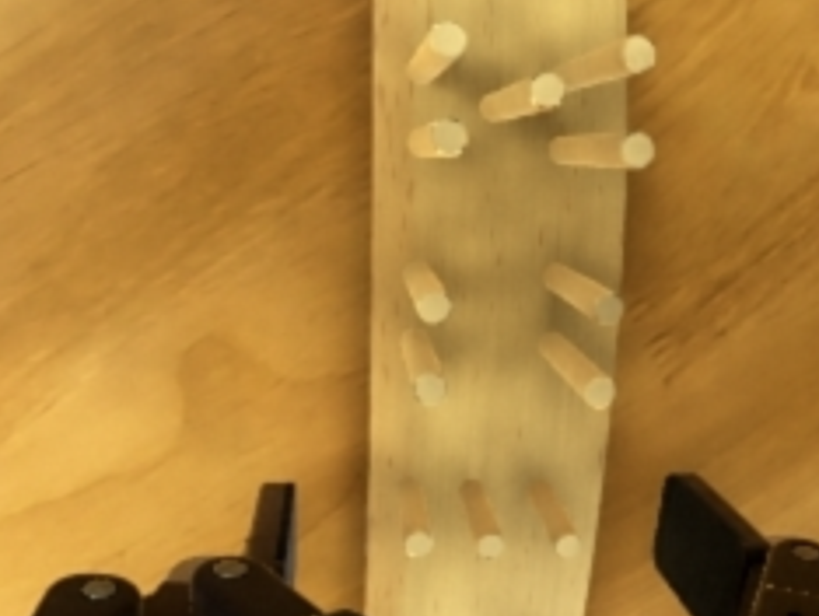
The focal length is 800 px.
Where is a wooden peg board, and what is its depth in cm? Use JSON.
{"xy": [481, 222], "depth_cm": 15.7}
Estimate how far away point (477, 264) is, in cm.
15.9
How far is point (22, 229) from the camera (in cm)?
17.2
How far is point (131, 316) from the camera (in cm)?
17.5
